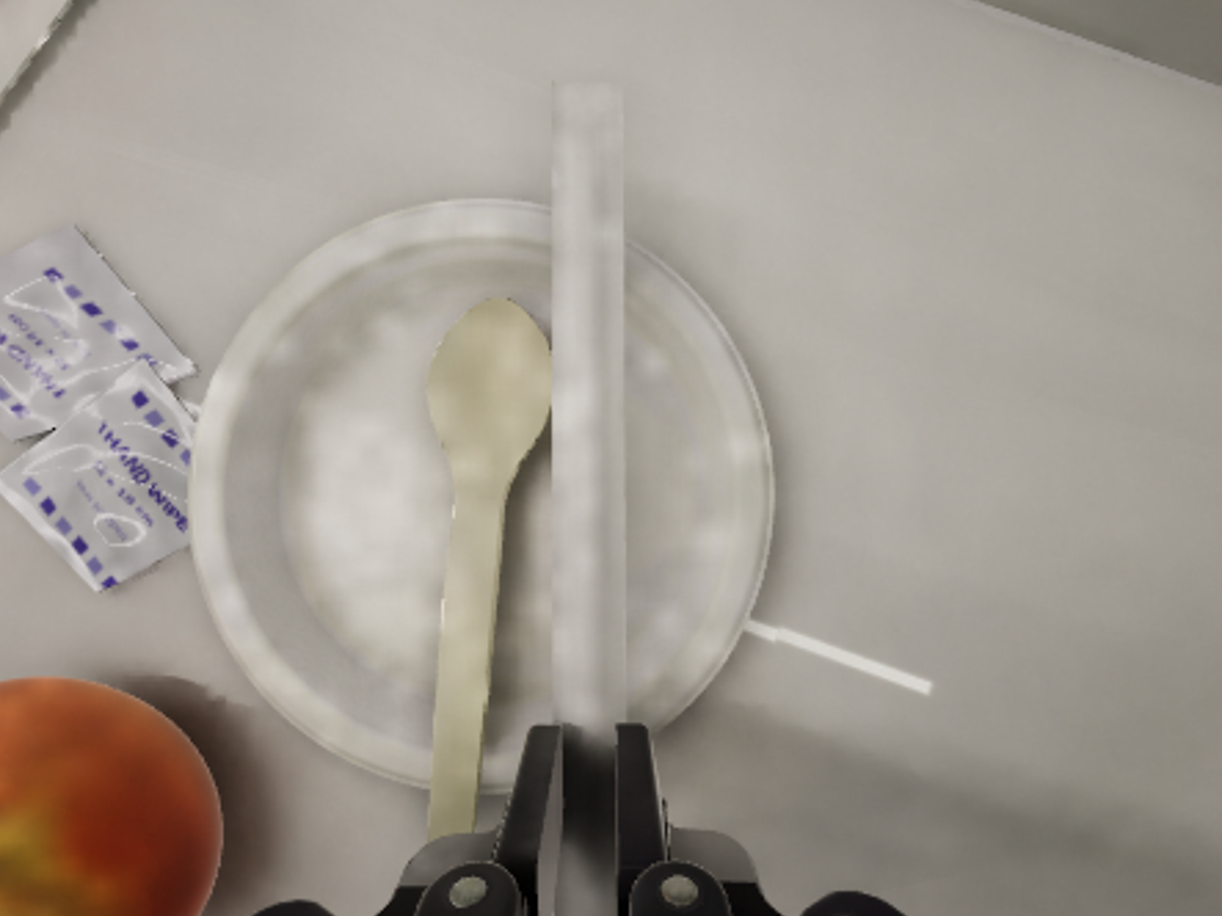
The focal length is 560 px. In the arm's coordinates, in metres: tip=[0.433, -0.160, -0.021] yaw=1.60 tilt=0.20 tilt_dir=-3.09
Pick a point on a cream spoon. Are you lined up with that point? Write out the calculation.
Cream spoon: at (464, 379)
Going straight down, the gripper lands at: (596, 722)
Gap right in the image ≈ -0.036 m
Gap up in the image ≈ 0.090 m
Image right, in the arm's axes = (cos(yaw), sin(yaw)) = (cos(1.60), sin(1.60)) = (-0.029, 1.000)
Image up, in the arm's axes = (-sin(yaw), cos(yaw)) = (-1.000, -0.029)
Move = gap right * image right + gap up * image up = -0.036 * (-0.029, 1.000) + 0.090 * (-1.000, -0.029) = (-0.089, -0.039) m
New position = tip + move = (0.433, -0.160) + (-0.089, -0.039) = (0.344, -0.199) m
Length of the move = sqrt((-0.089)^2 + (-0.039)^2) = 0.097 m
Lined up (within 0.02 m)? 0.097 >= 0.02, so no
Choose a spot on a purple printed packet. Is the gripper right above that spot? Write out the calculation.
Purple printed packet: at (128, 489)
Going straight down, the gripper lands at: (596, 722)
Gap right in the image ≈ -0.130 m
Gap up in the image ≈ 0.060 m
Image right, in the arm's axes = (cos(yaw), sin(yaw)) = (cos(1.60), sin(1.60)) = (-0.029, 1.000)
Image up, in the arm's axes = (-sin(yaw), cos(yaw)) = (-1.000, -0.029)
Move = gap right * image right + gap up * image up = -0.130 * (-0.029, 1.000) + 0.060 * (-1.000, -0.029) = (-0.056, -0.132) m
New position = tip + move = (0.433, -0.160) + (-0.056, -0.132) = (0.377, -0.292) m
Length of the move = sqrt((-0.056)^2 + (-0.132)^2) = 0.143 m
Lined up (within 0.02 m)? 0.143 >= 0.02, so no
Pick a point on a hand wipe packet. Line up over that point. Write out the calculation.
Hand wipe packet: at (62, 340)
Going straight down, the gripper lands at: (596, 722)
Gap right in the image ≈ -0.151 m
Gap up in the image ≈ 0.102 m
Image right, in the arm's axes = (cos(yaw), sin(yaw)) = (cos(1.60), sin(1.60)) = (-0.029, 1.000)
Image up, in the arm's axes = (-sin(yaw), cos(yaw)) = (-1.000, -0.029)
Move = gap right * image right + gap up * image up = -0.151 * (-0.029, 1.000) + 0.102 * (-1.000, -0.029) = (-0.098, -0.154) m
New position = tip + move = (0.433, -0.160) + (-0.098, -0.154) = (0.335, -0.314) m
Length of the move = sqrt((-0.098)^2 + (-0.154)^2) = 0.183 m
Lined up already (within 0.02 m)? 0.183 >= 0.02, so no
